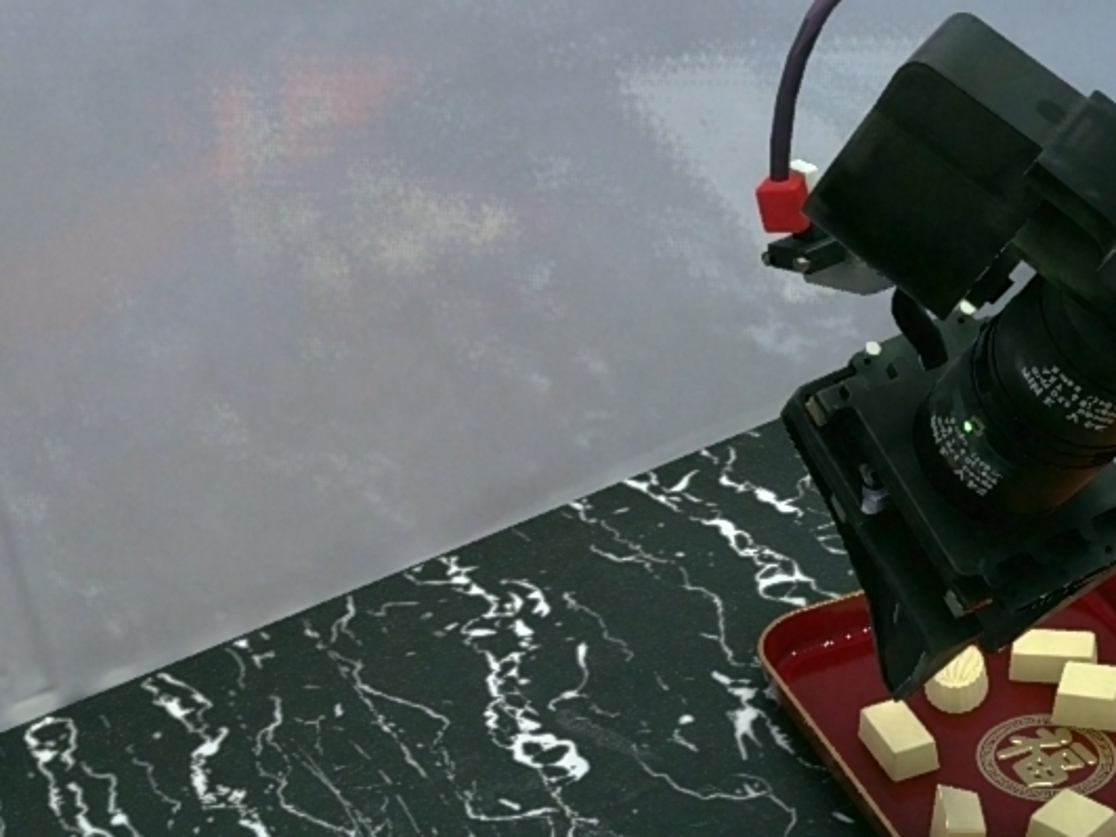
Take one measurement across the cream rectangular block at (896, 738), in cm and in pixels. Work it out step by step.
Real size ≈ 3.6 cm
Endpoints: (872, 706), (922, 773)
Apparent size = sqrt((922 - 872)^2 + (773 - 706)^2) = 84 px
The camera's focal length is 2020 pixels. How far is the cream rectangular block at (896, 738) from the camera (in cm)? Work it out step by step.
Distance = focal length * real size / apparent size = 2020 * 3.6 / 84 = 86.6 cm
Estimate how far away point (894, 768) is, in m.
0.831
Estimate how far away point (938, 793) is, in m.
0.789
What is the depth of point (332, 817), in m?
0.880
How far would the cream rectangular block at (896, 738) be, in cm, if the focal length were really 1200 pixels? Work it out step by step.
Distance = focal length * real size / apparent size = 1200 * 3.6 / 84 = 51.4 cm
